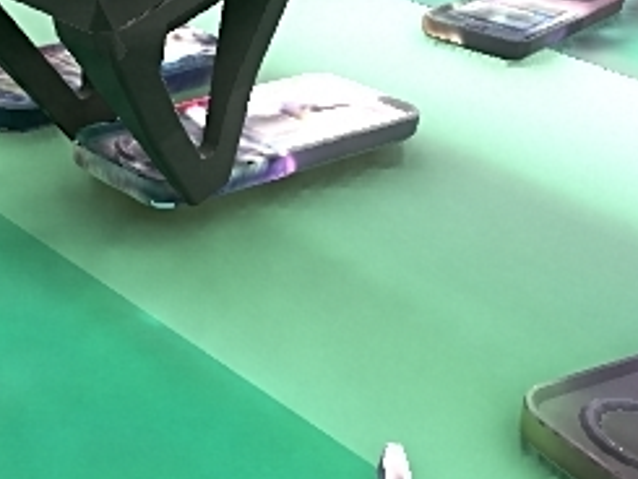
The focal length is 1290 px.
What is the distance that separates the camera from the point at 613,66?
1.759ft

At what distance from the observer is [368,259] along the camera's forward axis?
1.170 feet

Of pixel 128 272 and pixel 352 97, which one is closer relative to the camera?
pixel 128 272

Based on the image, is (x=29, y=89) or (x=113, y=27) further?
(x=29, y=89)

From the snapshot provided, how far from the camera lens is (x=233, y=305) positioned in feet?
1.061

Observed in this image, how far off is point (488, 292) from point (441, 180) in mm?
71

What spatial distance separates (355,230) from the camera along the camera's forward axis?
0.372 meters

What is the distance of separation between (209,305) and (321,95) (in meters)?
0.121

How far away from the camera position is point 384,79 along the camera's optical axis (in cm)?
49.1

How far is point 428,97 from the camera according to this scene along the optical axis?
479 millimetres

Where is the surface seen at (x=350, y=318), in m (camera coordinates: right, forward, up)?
(0.008, 0.326, -0.020)

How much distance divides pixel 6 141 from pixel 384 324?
0.470ft

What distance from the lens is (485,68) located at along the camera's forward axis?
1.691 feet

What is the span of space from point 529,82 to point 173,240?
8.09 inches

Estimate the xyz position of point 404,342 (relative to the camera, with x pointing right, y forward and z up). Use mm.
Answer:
(21, 319, -25)

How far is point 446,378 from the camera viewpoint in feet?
1.006

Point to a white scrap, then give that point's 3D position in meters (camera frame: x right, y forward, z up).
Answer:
[394, 469], at (0.015, 0.265, -0.047)

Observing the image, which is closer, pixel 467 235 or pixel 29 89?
pixel 29 89
